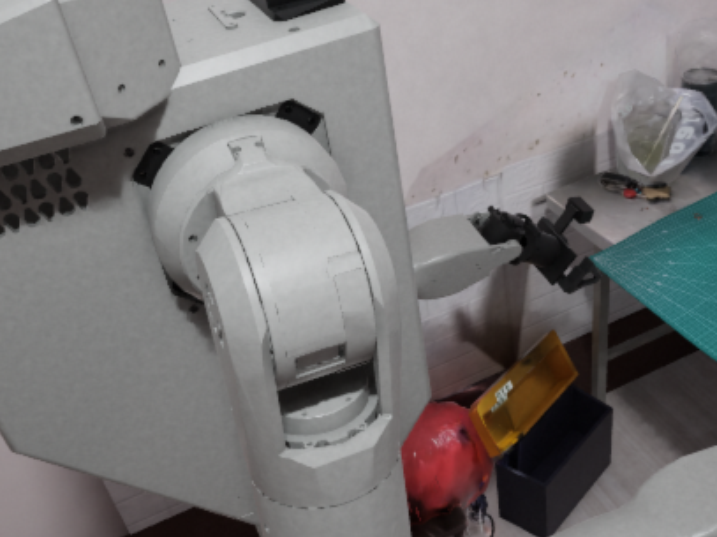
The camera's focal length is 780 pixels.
Query: In the actual world, the spot at pixel x=25, y=441 is how far from the small clutter located at x=631, y=185? I need it in metres.
Result: It's about 1.367 m.
Query: What's the range from the camera to the spot at pixel x=37, y=113? I need it in metres.
Result: Maybe 0.484 m.
Query: If I'm looking through this camera, how far away is the clear plastic bag located at x=691, y=138? I need it in metres.
Result: Looks like 1.606 m.
Query: camera distance: the small clutter located at x=631, y=185 less than the spot at pixel x=199, y=219? (yes/no)
Result: no
Query: Tell which is farther away: the spot at pixel x=94, y=444 or the spot at pixel x=233, y=189.
Result: That's the spot at pixel x=94, y=444.
